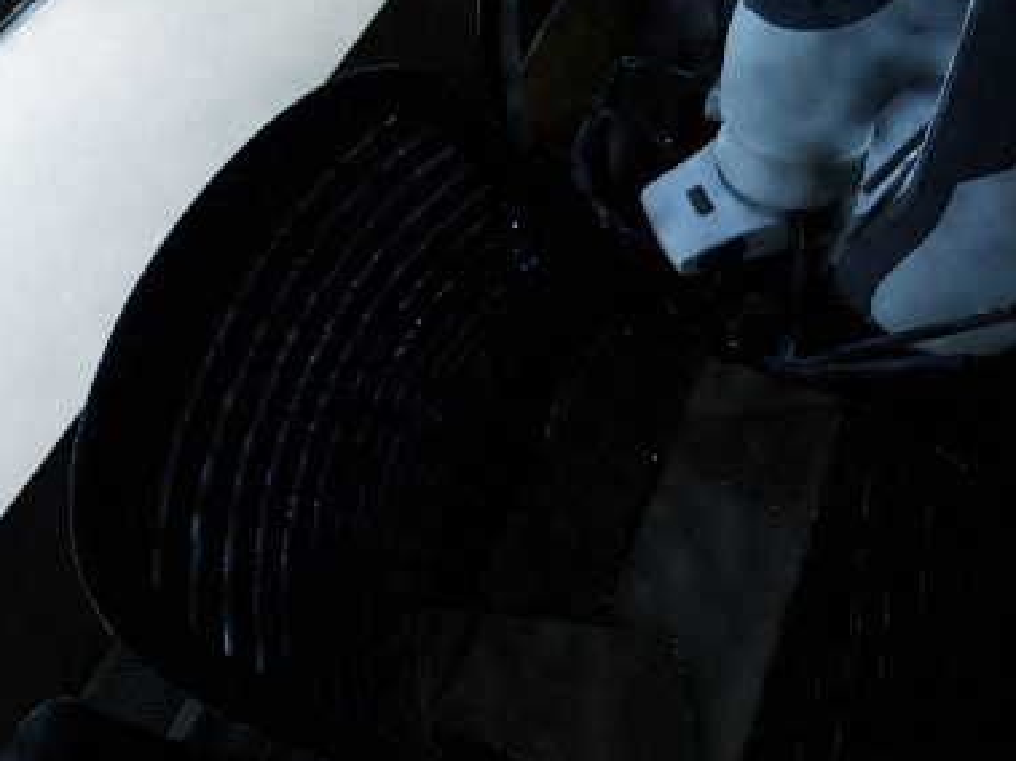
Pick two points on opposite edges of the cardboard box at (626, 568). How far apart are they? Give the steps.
True size ≈ 25.5 cm
Opposite edges: (506, 528), (819, 632)
Size in pixels = sqrt((819 - 506)^2 + (632 - 528)^2) = 330 px
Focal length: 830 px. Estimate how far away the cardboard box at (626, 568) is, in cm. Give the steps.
Depth = focal length * true size / size in pixels = 830 * 25.5 / 330 = 64.1 cm
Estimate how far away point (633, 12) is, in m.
0.85
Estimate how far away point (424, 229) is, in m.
0.67
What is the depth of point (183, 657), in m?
0.43
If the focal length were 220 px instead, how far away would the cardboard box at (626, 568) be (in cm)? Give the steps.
Depth = focal length * true size / size in pixels = 220 * 25.5 / 330 = 17.0 cm
